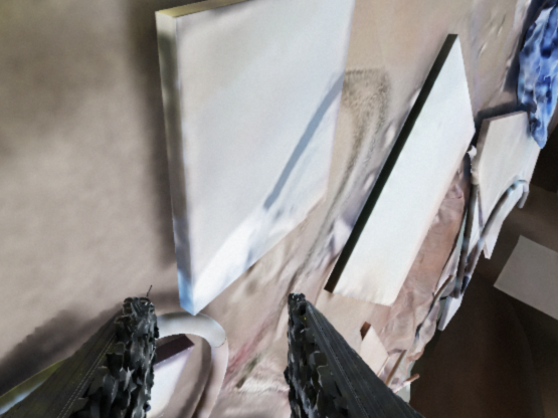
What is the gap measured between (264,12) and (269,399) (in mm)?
268

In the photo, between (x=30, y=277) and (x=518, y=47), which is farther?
(x=518, y=47)

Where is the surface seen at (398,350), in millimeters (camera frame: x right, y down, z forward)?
(146, 174, 573)

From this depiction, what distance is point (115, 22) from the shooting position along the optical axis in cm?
12.3

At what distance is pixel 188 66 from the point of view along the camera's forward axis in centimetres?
11.9

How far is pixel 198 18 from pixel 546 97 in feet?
2.333

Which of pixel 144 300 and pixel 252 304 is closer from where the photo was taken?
pixel 144 300

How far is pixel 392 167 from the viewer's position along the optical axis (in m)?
0.335

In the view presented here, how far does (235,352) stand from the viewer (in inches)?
10.17

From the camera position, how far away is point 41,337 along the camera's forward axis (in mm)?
145

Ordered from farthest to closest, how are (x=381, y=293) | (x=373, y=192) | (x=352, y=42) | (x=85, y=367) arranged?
1. (x=381, y=293)
2. (x=373, y=192)
3. (x=352, y=42)
4. (x=85, y=367)

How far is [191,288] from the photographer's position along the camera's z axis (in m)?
0.163

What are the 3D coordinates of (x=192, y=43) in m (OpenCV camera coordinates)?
(-0.024, -0.046, 0.117)

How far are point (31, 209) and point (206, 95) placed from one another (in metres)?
0.062

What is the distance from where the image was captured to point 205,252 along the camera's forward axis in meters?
0.162

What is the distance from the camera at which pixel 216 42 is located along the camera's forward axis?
0.412 feet

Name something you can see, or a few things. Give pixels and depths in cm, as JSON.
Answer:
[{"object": "crumpled blue cloth", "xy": [549, 66], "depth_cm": 62.0}]

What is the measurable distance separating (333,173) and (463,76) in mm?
200
